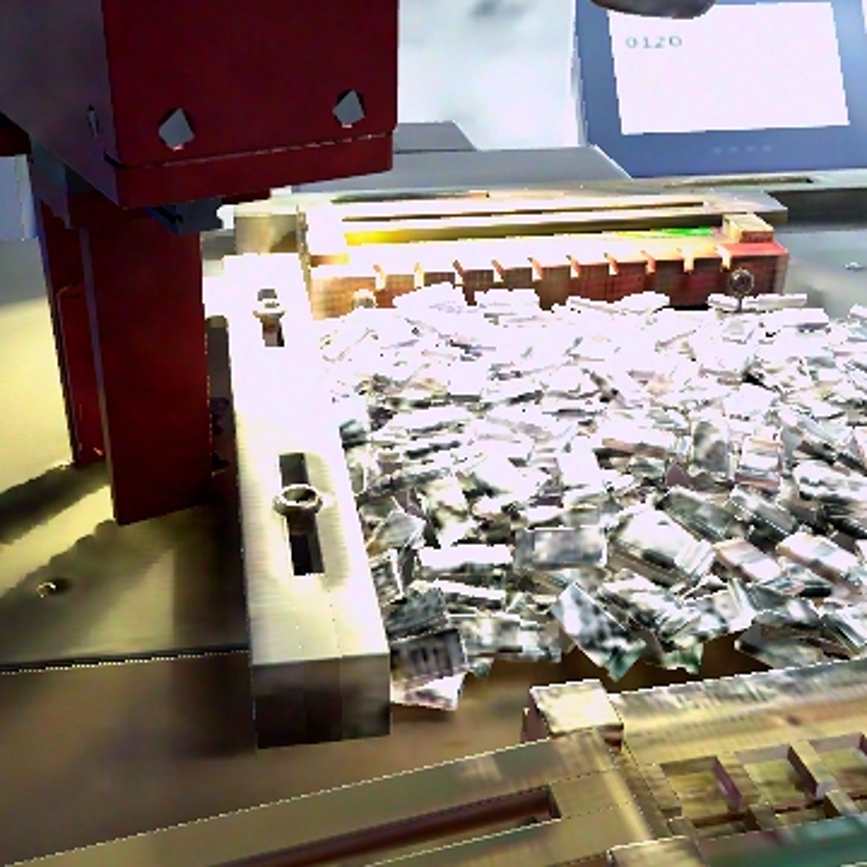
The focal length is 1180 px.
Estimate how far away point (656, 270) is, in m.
0.36
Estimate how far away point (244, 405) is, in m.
0.27
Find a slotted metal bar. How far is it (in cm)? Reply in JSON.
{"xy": [319, 687], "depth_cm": 19.1}
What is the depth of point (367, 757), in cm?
19.5
